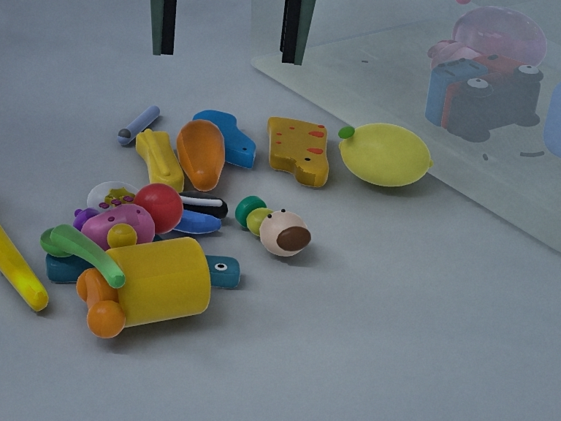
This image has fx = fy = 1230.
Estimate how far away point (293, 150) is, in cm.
81.8
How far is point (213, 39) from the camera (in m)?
1.001
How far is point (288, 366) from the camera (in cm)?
63.5
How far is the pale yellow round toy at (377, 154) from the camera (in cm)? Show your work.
Real size ≈ 5.8 cm
Edge pixels: (341, 154), (430, 154)
Size in the image = 430 - 341 = 89 px
Depth = focal length · real size / size in the image = 1230 · 5.8 / 89 = 80.2 cm
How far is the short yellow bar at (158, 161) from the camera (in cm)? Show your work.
Real size ≈ 1.9 cm
Edge pixels: (147, 166), (175, 156)
Size in the image = √((175 - 147)² + (166 - 156)²) = 30 px
Depth = focal length · real size / size in the image = 1230 · 1.9 / 30 = 77.9 cm
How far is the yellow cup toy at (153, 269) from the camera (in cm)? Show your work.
Real size ≈ 7.0 cm
Edge pixels: (76, 291), (205, 256)
Size in the image = √((205 - 76)² + (291 - 256)²) = 134 px
Depth = focal length · real size / size in the image = 1230 · 7.0 / 134 = 64.3 cm
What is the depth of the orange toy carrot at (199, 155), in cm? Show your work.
Real size ≈ 3.0 cm
Edge pixels: (178, 157), (224, 153)
Size in the image = √((224 - 178)² + (157 - 153)²) = 46 px
Depth = focal length · real size / size in the image = 1230 · 3.0 / 46 = 80.2 cm
